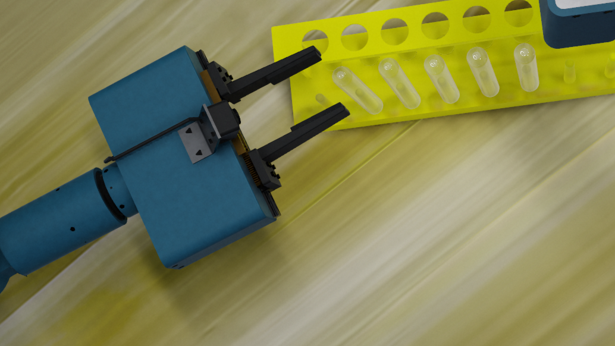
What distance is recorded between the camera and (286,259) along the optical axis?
1.10 meters

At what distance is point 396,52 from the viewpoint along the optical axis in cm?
101.5

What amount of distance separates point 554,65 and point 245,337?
0.34 metres

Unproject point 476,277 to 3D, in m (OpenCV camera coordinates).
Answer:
(0.138, 0.086, 1.071)

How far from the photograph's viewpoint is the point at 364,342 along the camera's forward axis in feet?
3.55

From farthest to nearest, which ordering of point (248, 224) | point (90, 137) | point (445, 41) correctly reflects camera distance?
point (90, 137) → point (445, 41) → point (248, 224)

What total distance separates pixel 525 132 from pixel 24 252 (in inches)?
16.31

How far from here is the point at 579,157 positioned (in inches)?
41.93

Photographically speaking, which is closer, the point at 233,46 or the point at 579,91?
the point at 579,91

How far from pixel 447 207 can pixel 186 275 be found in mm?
231

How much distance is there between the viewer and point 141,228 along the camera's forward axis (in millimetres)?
1132

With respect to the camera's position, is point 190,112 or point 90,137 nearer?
point 190,112

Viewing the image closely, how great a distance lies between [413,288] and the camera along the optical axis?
1.08m

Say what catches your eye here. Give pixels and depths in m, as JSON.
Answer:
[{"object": "empty test tube", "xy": [341, 74], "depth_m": 0.941}]

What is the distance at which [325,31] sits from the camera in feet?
3.37

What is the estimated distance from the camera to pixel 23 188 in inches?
45.57

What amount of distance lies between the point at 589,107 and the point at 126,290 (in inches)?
16.55

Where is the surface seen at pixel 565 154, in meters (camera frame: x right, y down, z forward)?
(0.210, -0.015, 1.067)
